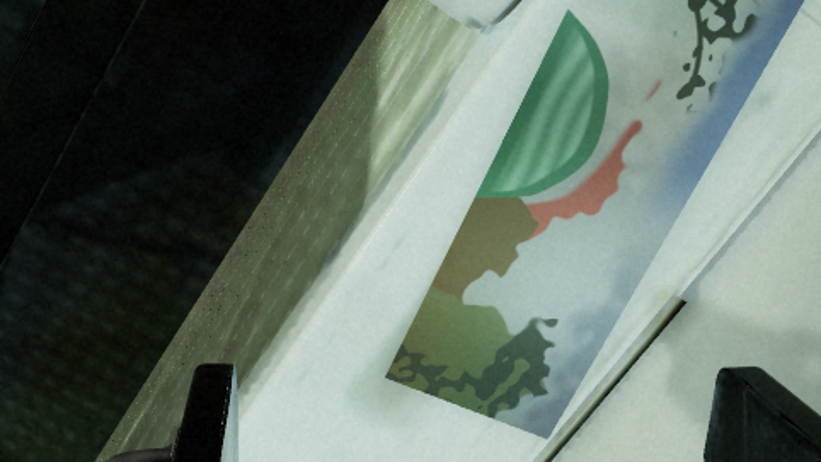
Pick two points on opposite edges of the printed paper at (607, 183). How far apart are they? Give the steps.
True span: about 7.6 cm
Edges: (510, 126), (674, 222)
Span in the image = sqrt((674 - 510)^2 + (222 - 126)^2) = 190 px
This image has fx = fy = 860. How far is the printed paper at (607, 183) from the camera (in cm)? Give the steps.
Depth = focal length * true span / span in the image = 860 * 7.6 / 190 = 34.4 cm
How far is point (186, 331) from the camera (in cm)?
77.6
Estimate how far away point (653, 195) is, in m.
0.331
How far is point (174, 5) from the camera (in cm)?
89.5
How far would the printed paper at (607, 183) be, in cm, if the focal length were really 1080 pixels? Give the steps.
Depth = focal length * true span / span in the image = 1080 * 7.6 / 190 = 43.2 cm
